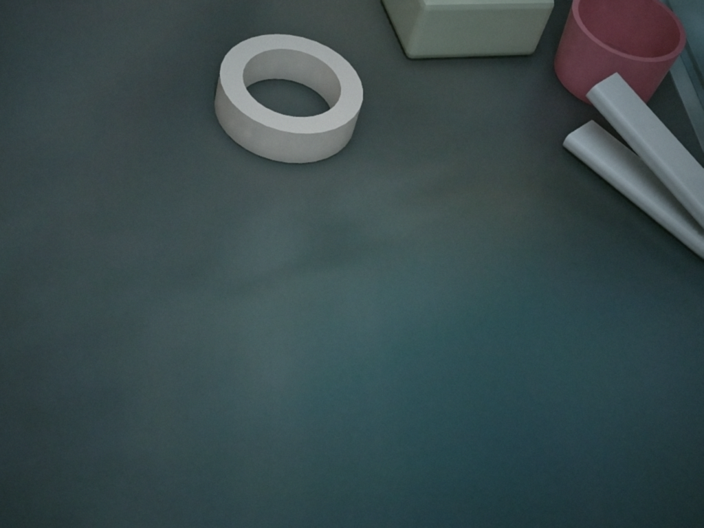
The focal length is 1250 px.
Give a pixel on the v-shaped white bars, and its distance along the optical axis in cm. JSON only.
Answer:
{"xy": [671, 178], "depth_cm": 55.3}

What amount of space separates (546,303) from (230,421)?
14.9 centimetres

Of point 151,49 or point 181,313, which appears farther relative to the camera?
point 151,49

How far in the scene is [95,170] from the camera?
51.9 centimetres

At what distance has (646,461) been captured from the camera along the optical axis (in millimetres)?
483

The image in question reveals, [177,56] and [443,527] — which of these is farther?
[177,56]

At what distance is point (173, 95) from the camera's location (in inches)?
21.94

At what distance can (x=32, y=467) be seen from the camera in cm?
42.5

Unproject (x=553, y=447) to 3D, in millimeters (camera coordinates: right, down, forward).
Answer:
(77, 70, 478)

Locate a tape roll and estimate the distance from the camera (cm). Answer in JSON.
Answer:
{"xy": [271, 60], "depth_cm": 56.8}

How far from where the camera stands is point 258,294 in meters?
0.495

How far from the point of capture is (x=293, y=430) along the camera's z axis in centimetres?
45.7

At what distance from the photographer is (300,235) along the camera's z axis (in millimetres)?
520

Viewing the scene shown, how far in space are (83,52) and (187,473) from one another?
0.719 feet

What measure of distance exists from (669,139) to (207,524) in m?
0.276

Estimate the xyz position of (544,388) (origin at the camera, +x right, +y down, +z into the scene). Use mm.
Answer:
(76, 49, 495)

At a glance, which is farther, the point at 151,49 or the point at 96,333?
the point at 151,49

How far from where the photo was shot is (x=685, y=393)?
50.9cm

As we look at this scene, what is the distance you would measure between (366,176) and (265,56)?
0.072 m
